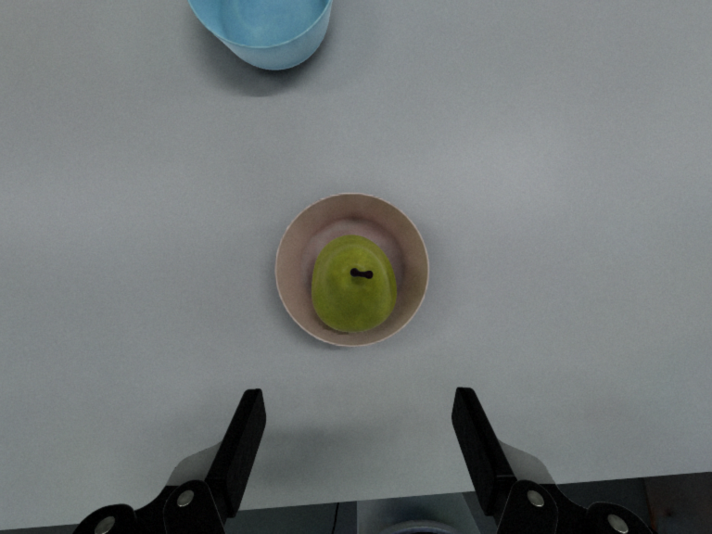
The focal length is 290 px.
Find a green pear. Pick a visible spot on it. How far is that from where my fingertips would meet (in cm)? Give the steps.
Where the fingertips would meet: at (358, 381), depth: about 14.1 cm
Green pear: at (347, 286), depth: about 17.9 cm
Forward = object depth - fingertip depth = 17.9 - 14.1 = 3.8 cm
Right of the fingertips: about -0.7 cm
Down from the fingertips: about -4.4 cm
Distance = sqrt(forward^2 + right^2 + down^2) = sqrt(3.8^2 + (-0.7)^2 + (-4.4)^2) = 5.9 cm
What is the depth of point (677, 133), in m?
0.267
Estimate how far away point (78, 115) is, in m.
0.267
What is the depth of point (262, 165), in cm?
26.7
